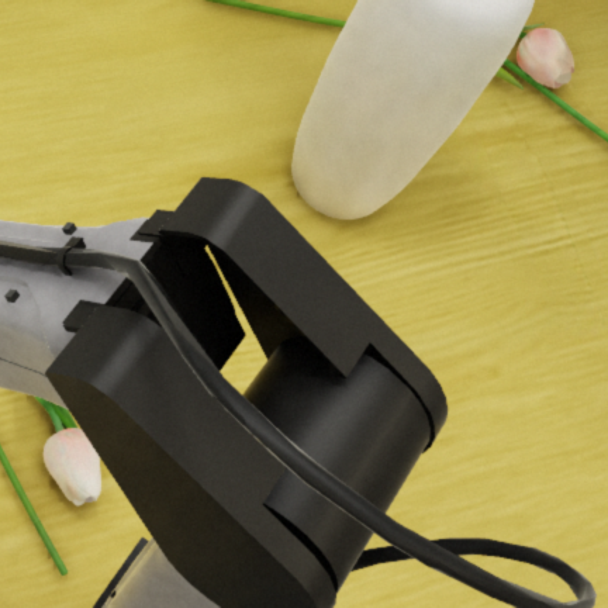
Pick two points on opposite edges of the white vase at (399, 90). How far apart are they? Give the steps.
Real span ≈ 9.4 cm
Edges: (329, 53), (459, 123)
Span in the image = √((459 − 329)² + (123 − 53)²) = 148 px
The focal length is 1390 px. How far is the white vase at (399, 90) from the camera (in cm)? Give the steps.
Distance = focal length × real span / span in the image = 1390 × 9.4 / 148 = 88.3 cm
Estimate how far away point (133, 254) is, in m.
0.45
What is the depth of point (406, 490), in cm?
91.1
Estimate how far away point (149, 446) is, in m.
0.42
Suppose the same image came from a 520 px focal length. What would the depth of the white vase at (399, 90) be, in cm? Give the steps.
Distance = focal length × real span / span in the image = 520 × 9.4 / 148 = 33.0 cm
